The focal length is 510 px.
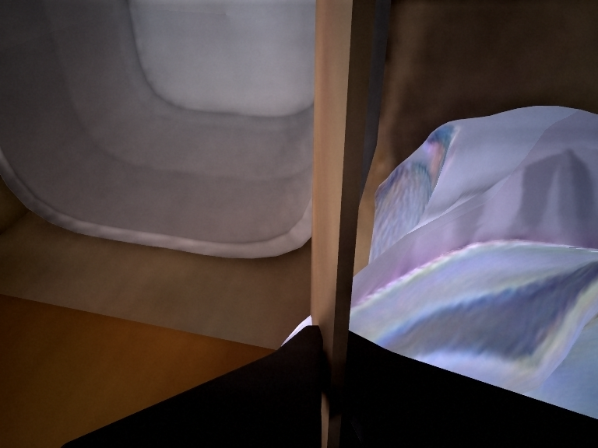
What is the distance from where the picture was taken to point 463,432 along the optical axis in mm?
40

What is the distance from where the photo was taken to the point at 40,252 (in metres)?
0.252

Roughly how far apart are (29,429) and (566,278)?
0.642 ft

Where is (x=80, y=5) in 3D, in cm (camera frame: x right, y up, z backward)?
(-11.7, 11.7, -27.3)

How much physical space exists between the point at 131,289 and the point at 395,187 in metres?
0.169

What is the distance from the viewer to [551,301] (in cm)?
18.4

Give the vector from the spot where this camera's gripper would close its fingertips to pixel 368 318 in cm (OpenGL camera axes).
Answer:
(1.7, -0.3, -5.6)

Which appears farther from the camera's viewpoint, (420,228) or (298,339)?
(420,228)

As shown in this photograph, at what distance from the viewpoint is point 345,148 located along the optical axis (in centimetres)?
4.7

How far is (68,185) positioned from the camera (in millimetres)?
272

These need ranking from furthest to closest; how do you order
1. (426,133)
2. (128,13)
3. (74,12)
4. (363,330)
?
(426,133)
(128,13)
(74,12)
(363,330)

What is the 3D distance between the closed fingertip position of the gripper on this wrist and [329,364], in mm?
42

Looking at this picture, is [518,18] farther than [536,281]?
Yes

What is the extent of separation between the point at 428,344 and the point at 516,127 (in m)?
0.130

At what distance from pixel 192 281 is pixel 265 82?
0.447 ft

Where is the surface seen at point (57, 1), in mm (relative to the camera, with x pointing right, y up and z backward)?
(-123, 114, -260)

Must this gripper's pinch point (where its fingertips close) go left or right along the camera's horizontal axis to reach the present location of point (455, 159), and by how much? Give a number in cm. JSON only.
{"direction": "right", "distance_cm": 7.2}

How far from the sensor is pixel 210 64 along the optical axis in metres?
0.310

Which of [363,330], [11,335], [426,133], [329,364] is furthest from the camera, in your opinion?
[426,133]

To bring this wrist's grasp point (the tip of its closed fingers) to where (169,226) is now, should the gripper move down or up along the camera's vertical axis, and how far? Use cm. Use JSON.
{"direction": "up", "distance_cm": 2.7}

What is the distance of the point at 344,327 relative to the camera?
0.061m

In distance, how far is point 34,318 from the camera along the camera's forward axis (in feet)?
0.709

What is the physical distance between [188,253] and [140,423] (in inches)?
8.40

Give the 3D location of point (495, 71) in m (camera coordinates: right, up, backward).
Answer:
(0.125, 0.097, -0.325)

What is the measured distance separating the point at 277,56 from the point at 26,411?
218 millimetres

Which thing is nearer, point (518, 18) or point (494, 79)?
point (518, 18)

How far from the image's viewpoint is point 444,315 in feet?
0.594
